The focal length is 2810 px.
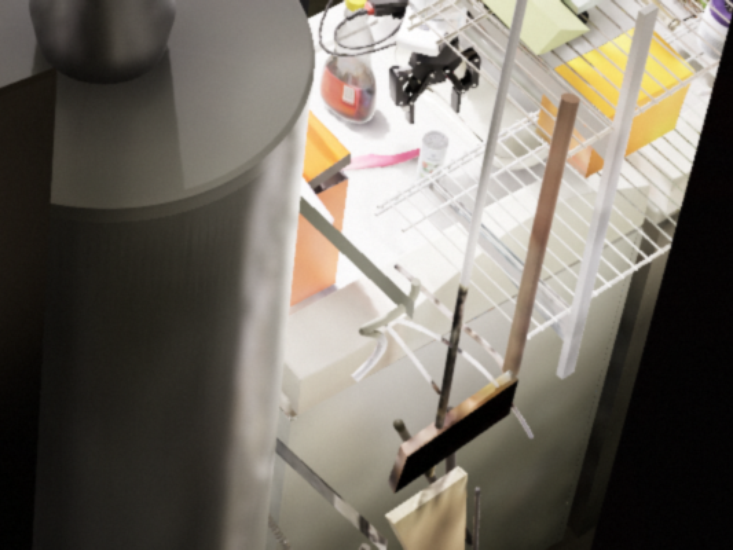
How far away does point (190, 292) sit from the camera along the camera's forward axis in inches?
124.94

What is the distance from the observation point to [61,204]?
9.884ft

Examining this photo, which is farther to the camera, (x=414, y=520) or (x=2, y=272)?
(x=414, y=520)

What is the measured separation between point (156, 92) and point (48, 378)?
15.02 inches

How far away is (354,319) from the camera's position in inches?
160.78

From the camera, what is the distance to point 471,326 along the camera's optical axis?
4231 mm

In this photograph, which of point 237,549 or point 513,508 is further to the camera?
point 513,508

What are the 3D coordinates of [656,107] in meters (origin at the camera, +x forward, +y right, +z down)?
(3.954, 0.409, -0.235)

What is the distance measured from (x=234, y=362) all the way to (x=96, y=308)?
0.250 metres

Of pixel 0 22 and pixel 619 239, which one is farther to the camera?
pixel 619 239

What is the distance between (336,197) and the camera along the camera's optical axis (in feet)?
13.270

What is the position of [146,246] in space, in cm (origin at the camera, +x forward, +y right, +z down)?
(308.0, -24.1, -3.1)

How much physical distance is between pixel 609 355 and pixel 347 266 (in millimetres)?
591

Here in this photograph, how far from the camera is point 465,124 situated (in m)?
4.431

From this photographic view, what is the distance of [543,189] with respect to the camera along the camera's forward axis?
11.510ft

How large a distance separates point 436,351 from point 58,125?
1.262 metres

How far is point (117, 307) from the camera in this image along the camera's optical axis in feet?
10.345
